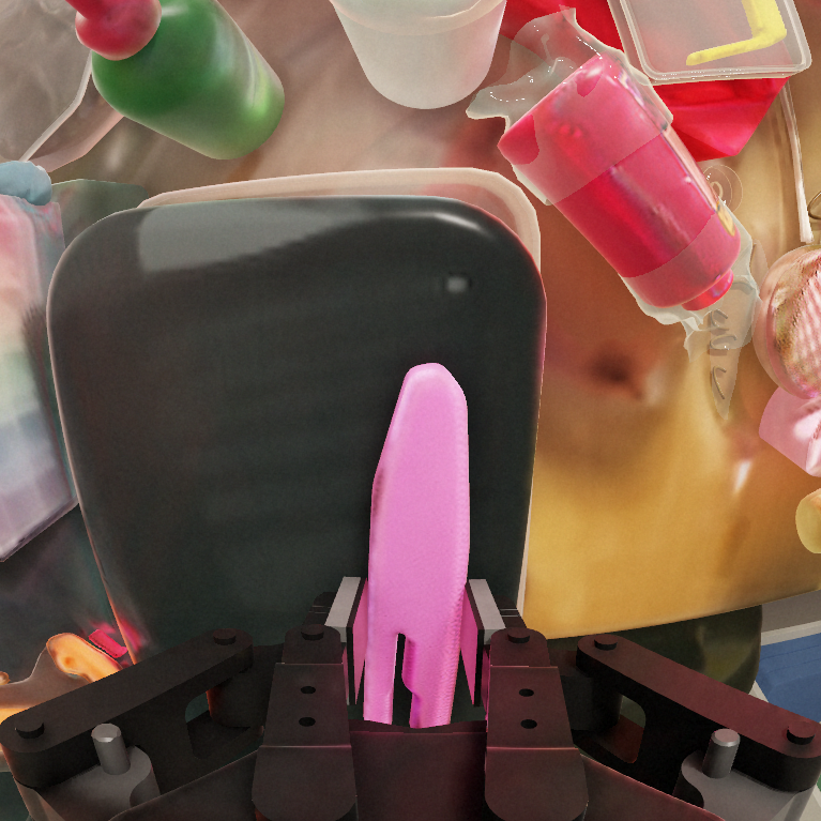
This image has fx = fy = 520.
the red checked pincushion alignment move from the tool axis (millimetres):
right 165, then up 94
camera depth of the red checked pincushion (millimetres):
189
